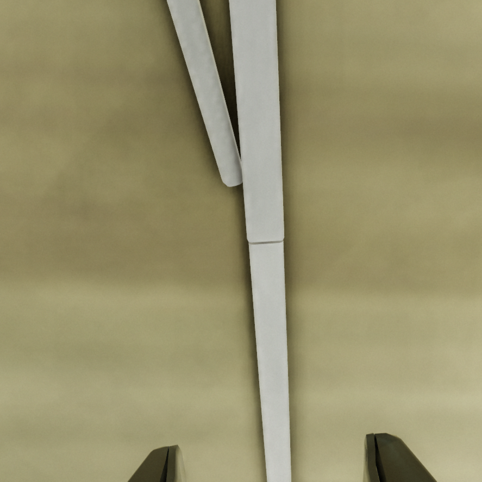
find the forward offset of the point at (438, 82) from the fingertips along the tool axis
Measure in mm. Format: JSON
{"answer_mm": 52}
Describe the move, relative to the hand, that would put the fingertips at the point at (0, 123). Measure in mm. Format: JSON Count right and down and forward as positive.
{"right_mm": -41, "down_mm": -29, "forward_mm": 51}
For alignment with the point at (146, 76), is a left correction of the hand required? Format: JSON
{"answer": true}
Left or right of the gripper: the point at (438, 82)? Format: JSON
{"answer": "right"}
